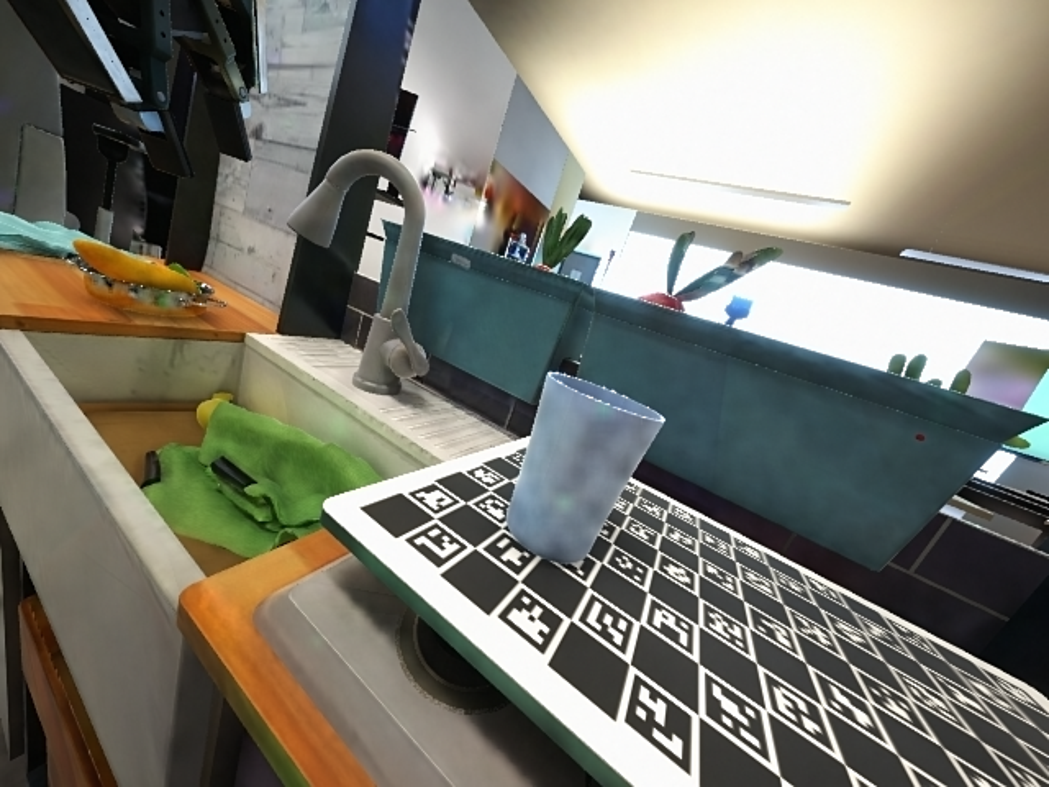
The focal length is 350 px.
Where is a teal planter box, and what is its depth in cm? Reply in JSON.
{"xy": [859, 468], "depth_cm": 22.0}
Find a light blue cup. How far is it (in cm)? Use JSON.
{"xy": [587, 463], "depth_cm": 12.3}
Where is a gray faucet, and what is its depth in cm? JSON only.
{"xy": [322, 218], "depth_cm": 32.6}
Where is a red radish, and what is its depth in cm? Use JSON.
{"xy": [699, 287], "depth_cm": 27.6}
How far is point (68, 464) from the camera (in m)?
0.18
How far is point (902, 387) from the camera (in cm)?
20.2
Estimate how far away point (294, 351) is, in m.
0.39
